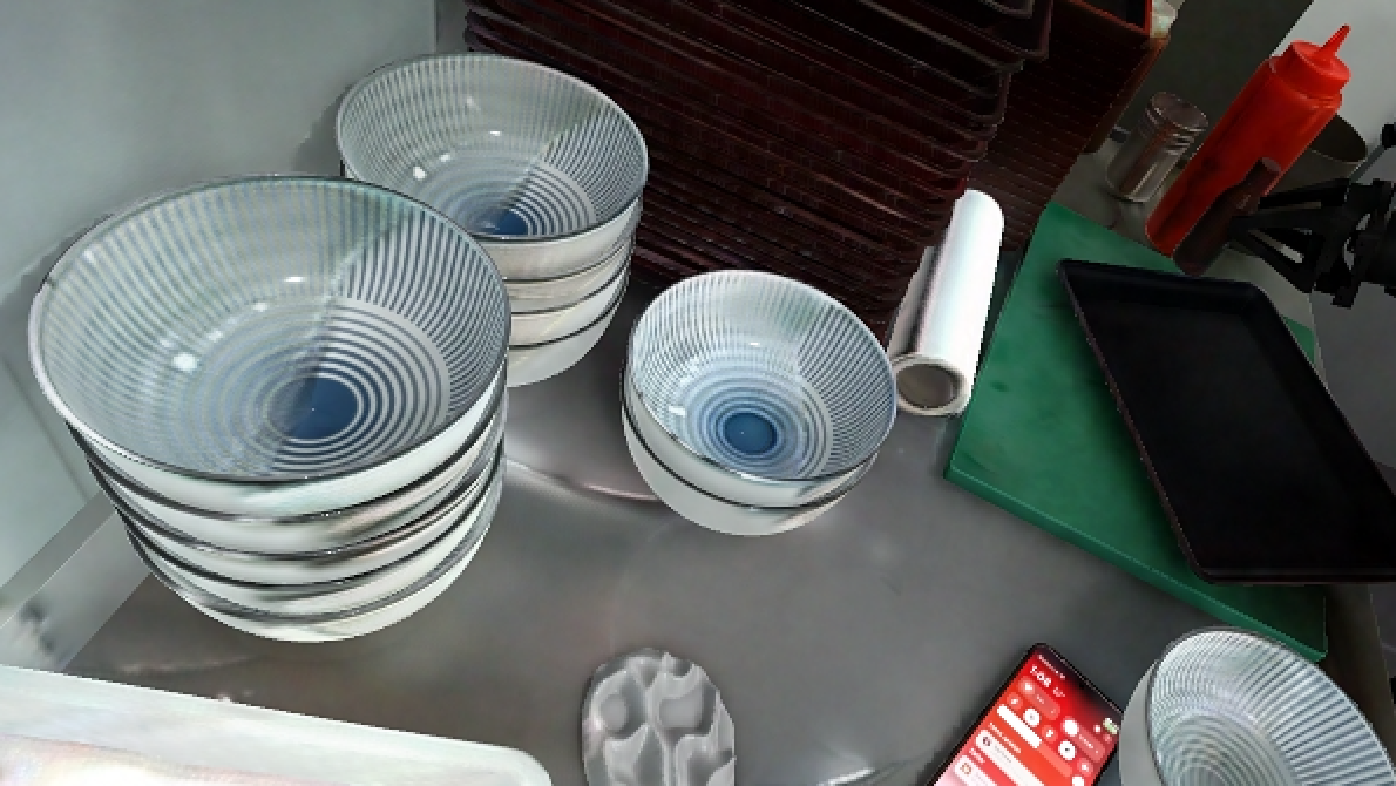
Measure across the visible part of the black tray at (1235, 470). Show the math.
Actual span ≈ 31.7 cm
Edge pixels: (1124, 265), (1326, 584)
Apparent span = √((1326 − 1124)² + (584 − 265)²) = 378 px
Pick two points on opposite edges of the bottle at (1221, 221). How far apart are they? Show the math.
Actual span ≈ 8.7 cm
Edge pixels: (1182, 271), (1251, 185)
Apparent span = √((1251 − 1182)² + (271 − 185)²) = 110 px
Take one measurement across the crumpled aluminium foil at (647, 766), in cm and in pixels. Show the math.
Actual span ≈ 7.8 cm
Edge pixels: (589, 784), (733, 740)
Apparent span = √((733 − 589)² + (784 − 740)²) = 151 px
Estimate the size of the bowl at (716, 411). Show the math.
Actual span ≈ 15.6 cm
Edge pixels: (633, 326), (879, 449)
Apparent span = √((879 − 633)² + (449 − 326)²) = 275 px
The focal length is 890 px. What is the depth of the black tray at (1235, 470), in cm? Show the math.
Depth = focal length × actual span / apparent span = 890 × 31.7 / 378 = 74.6 cm
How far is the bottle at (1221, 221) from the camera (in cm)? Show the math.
Depth = focal length × actual span / apparent span = 890 × 8.7 / 110 = 70.4 cm
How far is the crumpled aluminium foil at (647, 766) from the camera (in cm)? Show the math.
Depth = focal length × actual span / apparent span = 890 × 7.8 / 151 = 46.0 cm
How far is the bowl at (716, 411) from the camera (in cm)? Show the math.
Depth = focal length × actual span / apparent span = 890 × 15.6 / 275 = 50.5 cm
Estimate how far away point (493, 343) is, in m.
0.378
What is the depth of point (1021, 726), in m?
0.529
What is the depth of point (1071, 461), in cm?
66.9
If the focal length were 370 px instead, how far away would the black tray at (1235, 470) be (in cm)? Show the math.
Depth = focal length × actual span / apparent span = 370 × 31.7 / 378 = 31.0 cm
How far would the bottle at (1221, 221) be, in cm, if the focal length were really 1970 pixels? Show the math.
Depth = focal length × actual span / apparent span = 1970 × 8.7 / 110 = 155.8 cm
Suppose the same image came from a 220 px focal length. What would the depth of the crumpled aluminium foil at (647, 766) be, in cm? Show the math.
Depth = focal length × actual span / apparent span = 220 × 7.8 / 151 = 11.4 cm
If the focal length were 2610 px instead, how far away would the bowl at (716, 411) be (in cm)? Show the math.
Depth = focal length × actual span / apparent span = 2610 × 15.6 / 275 = 148.1 cm
